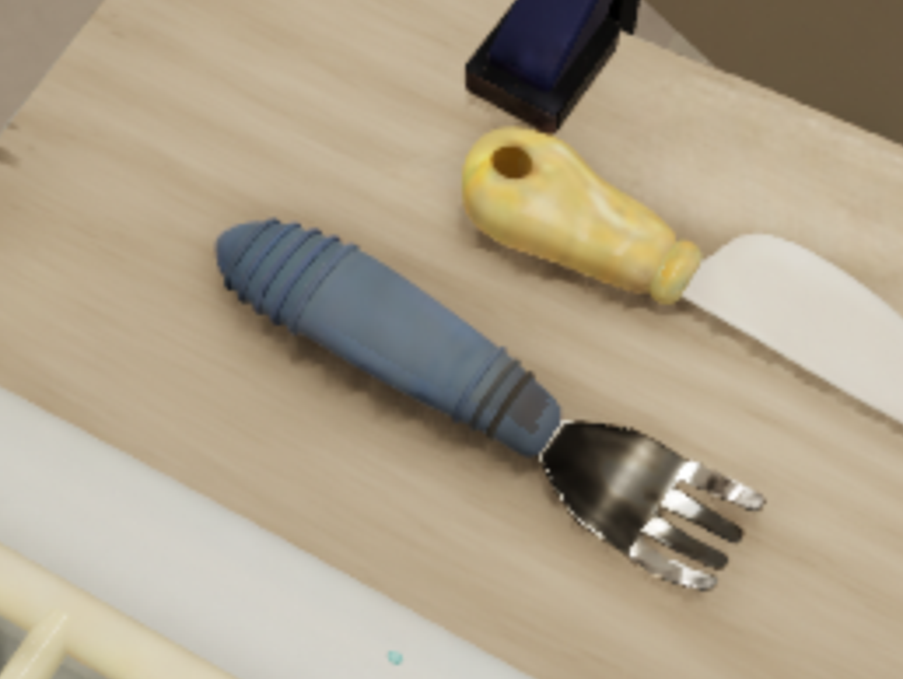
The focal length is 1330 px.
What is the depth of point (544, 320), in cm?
29.8
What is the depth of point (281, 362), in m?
0.291
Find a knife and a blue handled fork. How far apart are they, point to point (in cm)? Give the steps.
Knife: pixel (855, 355), depth ≈ 29.3 cm
Blue handled fork: pixel (355, 313), depth ≈ 27.5 cm
Gap in the image plane ≈ 10.8 cm
Depth gap = 29.3 - 27.5 = 1.8 cm
Distance = √(gap in the image plane² + depth gap²) = √(10.8² + 1.8²) = 10.9 cm
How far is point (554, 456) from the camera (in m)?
0.280
